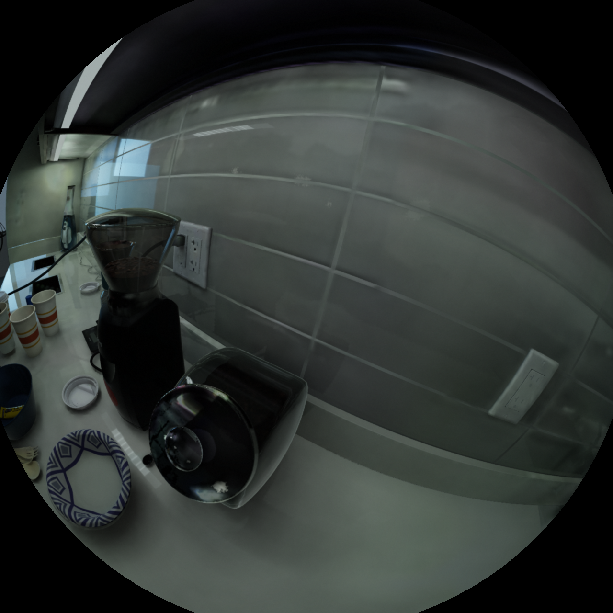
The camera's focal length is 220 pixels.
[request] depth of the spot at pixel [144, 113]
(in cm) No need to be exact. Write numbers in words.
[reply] thirty-four centimetres
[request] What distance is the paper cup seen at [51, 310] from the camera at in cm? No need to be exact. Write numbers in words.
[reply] thirty-two centimetres
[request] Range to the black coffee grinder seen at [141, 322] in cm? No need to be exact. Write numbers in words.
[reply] twenty-four centimetres
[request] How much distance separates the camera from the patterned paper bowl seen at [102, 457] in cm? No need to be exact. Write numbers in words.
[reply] eighteen centimetres
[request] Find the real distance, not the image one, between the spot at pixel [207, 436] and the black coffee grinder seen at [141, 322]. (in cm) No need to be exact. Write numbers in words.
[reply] seventeen centimetres
